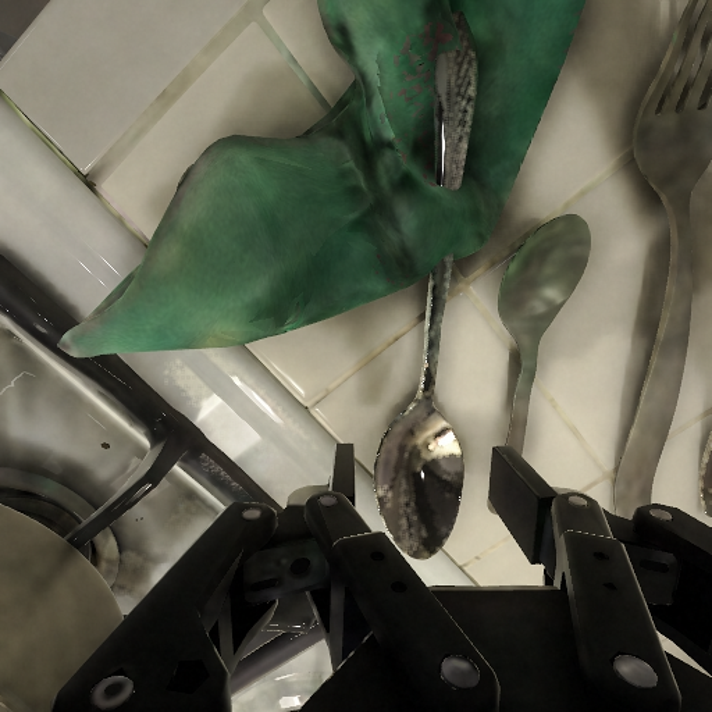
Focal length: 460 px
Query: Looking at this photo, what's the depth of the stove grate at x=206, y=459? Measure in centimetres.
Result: 20cm
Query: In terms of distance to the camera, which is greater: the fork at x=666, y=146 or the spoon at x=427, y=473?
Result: the spoon
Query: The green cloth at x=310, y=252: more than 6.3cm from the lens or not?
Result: yes
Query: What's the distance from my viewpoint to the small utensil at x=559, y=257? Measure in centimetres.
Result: 16cm
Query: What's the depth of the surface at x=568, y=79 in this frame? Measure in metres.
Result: 0.15m
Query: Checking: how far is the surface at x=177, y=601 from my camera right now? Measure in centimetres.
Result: 8cm
